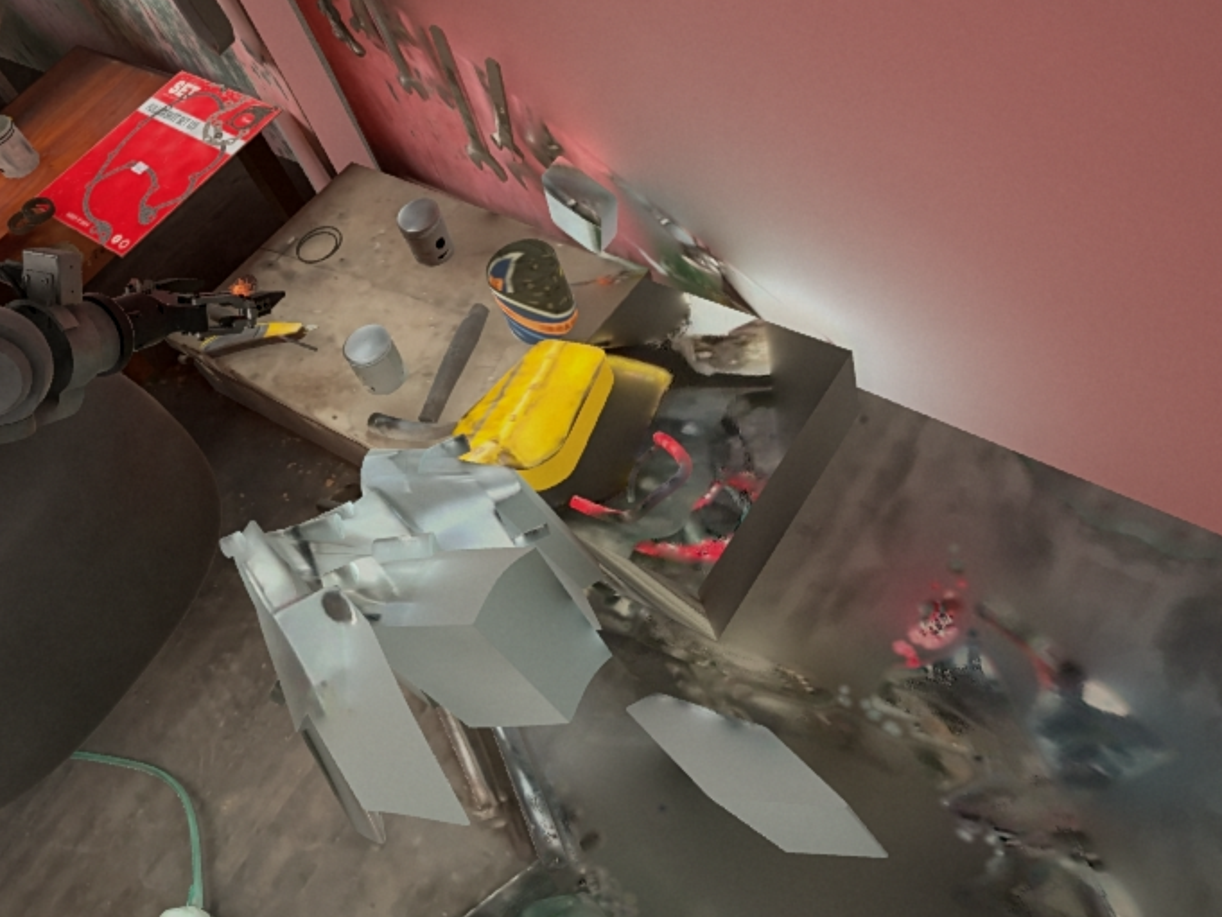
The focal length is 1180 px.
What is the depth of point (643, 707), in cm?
106.2
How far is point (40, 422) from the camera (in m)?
0.96
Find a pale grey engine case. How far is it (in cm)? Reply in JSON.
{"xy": [505, 645], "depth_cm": 93.9}
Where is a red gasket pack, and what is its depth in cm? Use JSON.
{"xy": [192, 135], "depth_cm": 165.3}
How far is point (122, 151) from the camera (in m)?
1.67
